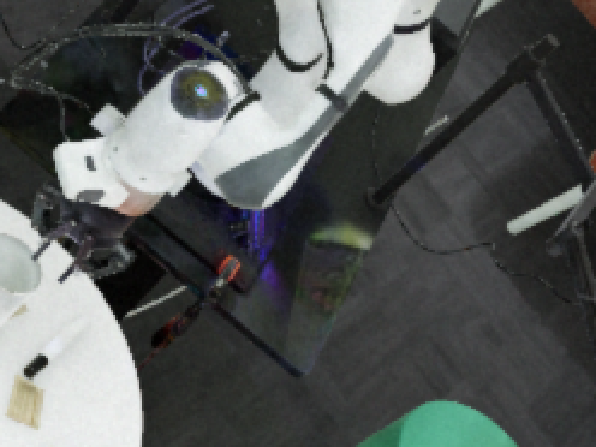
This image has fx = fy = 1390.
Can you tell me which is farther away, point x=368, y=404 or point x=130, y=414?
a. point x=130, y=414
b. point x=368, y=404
b

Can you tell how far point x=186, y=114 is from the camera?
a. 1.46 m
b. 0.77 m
a

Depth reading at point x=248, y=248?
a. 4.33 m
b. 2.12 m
b

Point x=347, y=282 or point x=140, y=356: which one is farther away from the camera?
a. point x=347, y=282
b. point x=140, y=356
b

